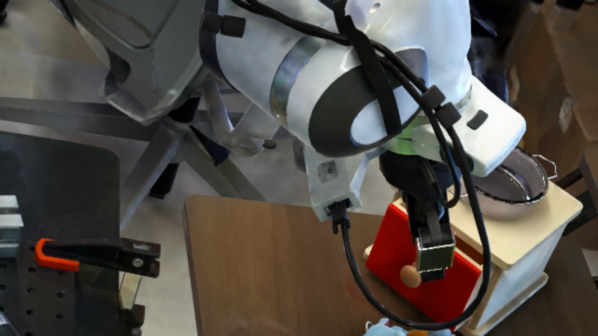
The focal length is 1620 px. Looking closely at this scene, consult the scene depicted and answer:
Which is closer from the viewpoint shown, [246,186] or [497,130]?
[497,130]

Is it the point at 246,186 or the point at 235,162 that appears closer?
the point at 246,186

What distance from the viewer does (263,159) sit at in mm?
2867

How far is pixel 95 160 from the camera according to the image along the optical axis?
1.54 meters

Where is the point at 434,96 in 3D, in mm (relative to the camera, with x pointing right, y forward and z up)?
(101, 1199, 53)

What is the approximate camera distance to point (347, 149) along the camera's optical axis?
1.23m

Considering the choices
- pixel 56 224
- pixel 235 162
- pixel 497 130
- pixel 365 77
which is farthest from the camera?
pixel 235 162

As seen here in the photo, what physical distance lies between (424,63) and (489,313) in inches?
18.02

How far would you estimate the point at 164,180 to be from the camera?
2644 mm

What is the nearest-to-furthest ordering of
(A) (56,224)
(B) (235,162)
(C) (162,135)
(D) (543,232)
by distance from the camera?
(A) (56,224) < (D) (543,232) < (C) (162,135) < (B) (235,162)

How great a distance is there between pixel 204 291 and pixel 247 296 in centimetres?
4.3

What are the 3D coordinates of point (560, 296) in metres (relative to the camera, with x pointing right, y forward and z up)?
(0.276, 1.711, -0.136)

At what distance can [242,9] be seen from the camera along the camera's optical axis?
1255 millimetres

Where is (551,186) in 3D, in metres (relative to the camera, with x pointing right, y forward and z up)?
(0.259, 1.659, -0.019)

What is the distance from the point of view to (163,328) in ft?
8.16

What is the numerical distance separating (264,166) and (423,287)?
4.162 ft

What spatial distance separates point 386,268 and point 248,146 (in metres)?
0.58

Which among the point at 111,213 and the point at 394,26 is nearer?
the point at 394,26

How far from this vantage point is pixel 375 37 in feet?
3.98

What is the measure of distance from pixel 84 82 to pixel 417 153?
163.8cm

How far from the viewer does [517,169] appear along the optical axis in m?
1.65

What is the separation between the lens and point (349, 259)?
1287mm

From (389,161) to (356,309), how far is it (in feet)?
0.93
